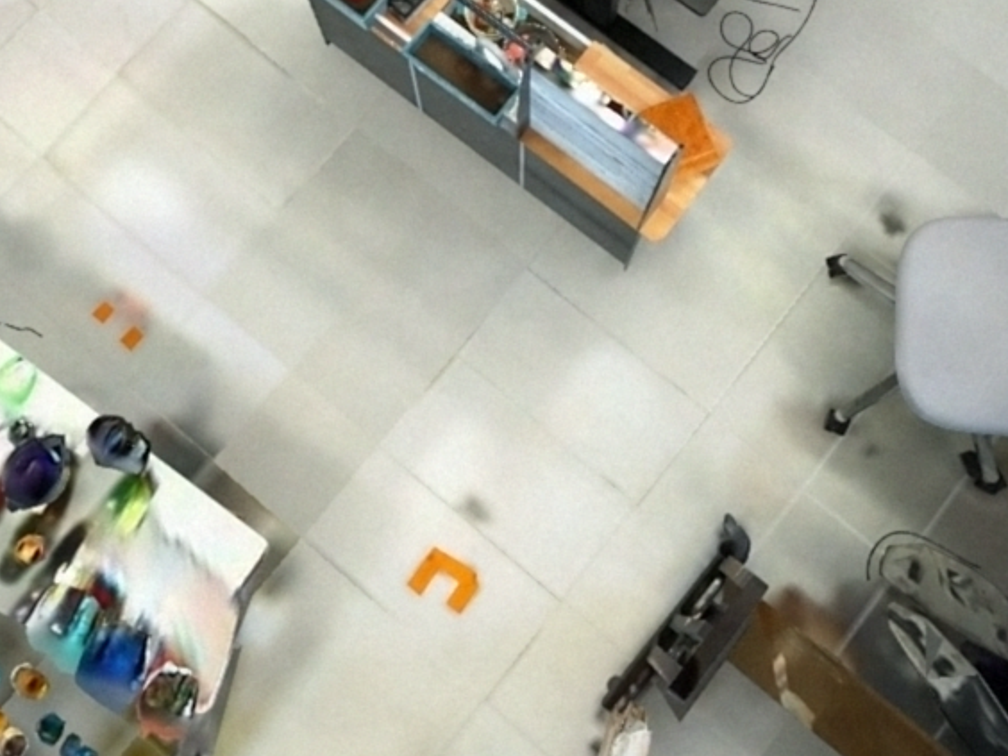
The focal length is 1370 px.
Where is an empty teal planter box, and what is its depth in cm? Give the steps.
Position in the image: (438, 59)
Edge pixels: (414, 35), (512, 108)
Size in pixels = √((512 - 414)² + (108 - 35)²) = 122 px
Real size ≈ 26.6 cm
Depth = focal length × real size / size in pixels = 1370 × 26.6 / 122 = 298.7 cm
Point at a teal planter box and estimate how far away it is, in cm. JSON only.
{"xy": [352, 8], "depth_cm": 302.9}
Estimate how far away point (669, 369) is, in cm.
354.4
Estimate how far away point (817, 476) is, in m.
3.476
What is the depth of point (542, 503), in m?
3.467
